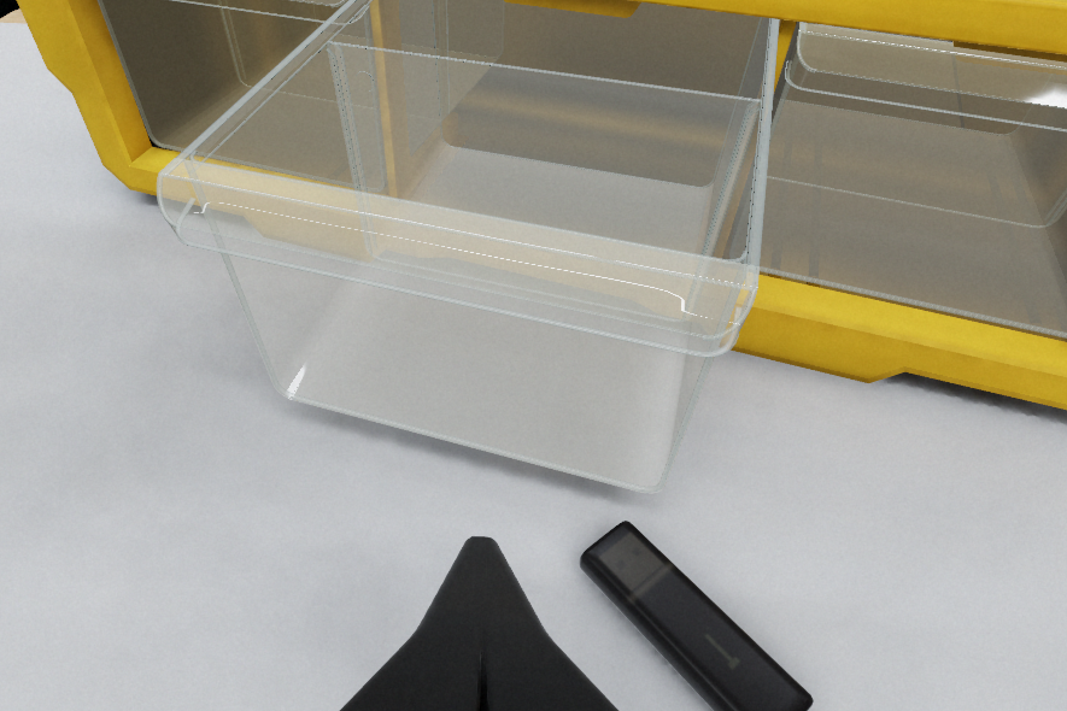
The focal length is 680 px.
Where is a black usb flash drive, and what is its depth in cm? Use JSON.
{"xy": [644, 577], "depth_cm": 17.2}
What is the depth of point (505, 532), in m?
0.191
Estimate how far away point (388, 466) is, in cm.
20.6
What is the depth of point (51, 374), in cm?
23.3
